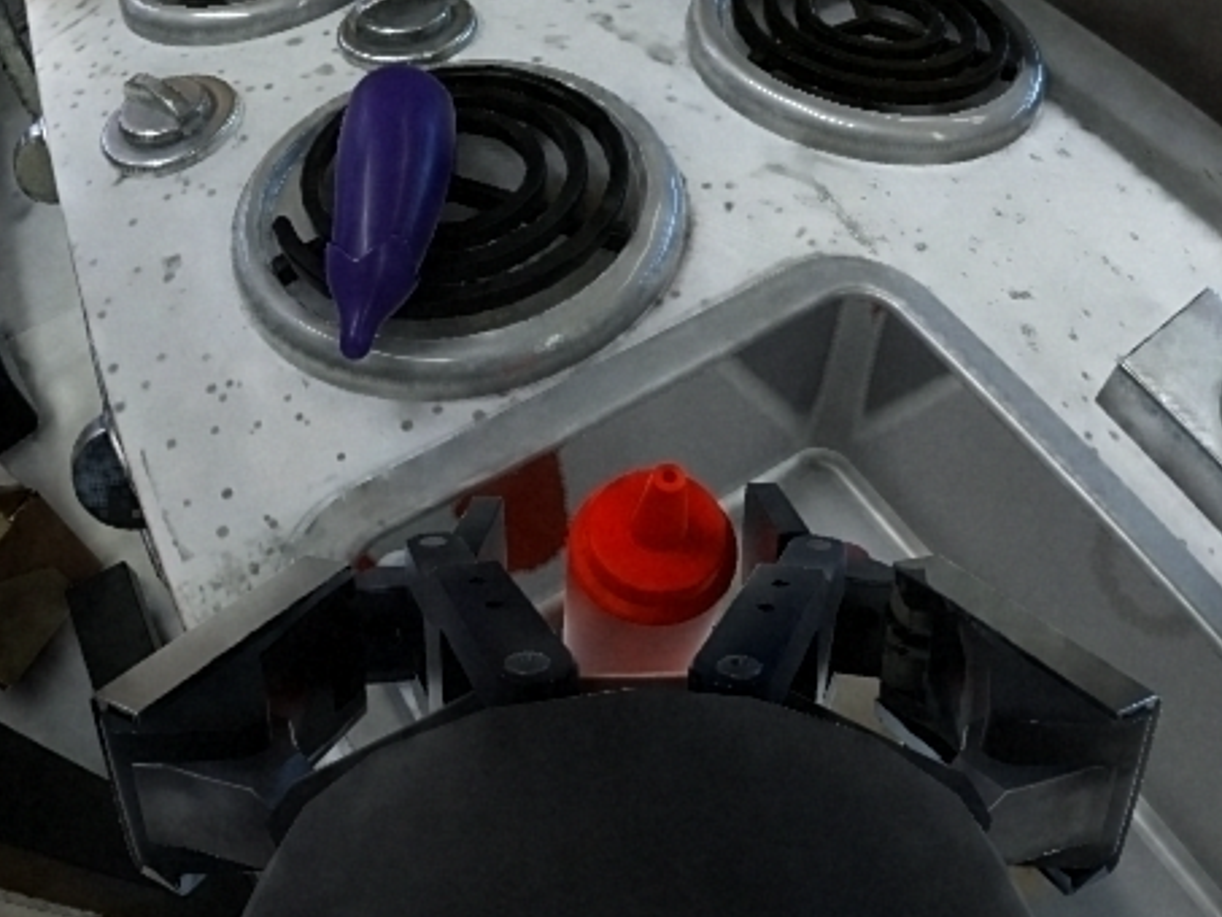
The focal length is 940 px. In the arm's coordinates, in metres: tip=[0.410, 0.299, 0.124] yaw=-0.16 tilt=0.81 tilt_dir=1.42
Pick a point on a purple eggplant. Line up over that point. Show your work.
Purple eggplant: at (419, 125)
Spot straight below the gripper: (622, 651)
Error right in the picture ≈ -0.050 m
Error up in the picture ≈ 0.092 m
Picture right, in the arm's axes = (cos(yaw), sin(yaw)) = (cos(-0.16), sin(-0.16)) = (0.987, -0.159)
Picture up, in the arm's axes = (-sin(yaw), cos(yaw)) = (0.159, 0.987)
Move = error right * picture right + error up * picture up = -0.050 * (0.987, -0.159) + 0.092 * (0.159, 0.987) = (-0.035, 0.099) m
New position = tip + move = (0.410, 0.299) + (-0.035, 0.099) = (0.375, 0.398) m
Length of the move = sqrt((-0.035)^2 + 0.099^2) = 0.105 m
Lined up before moving (within 0.02 m)? 0.105 >= 0.02, so no
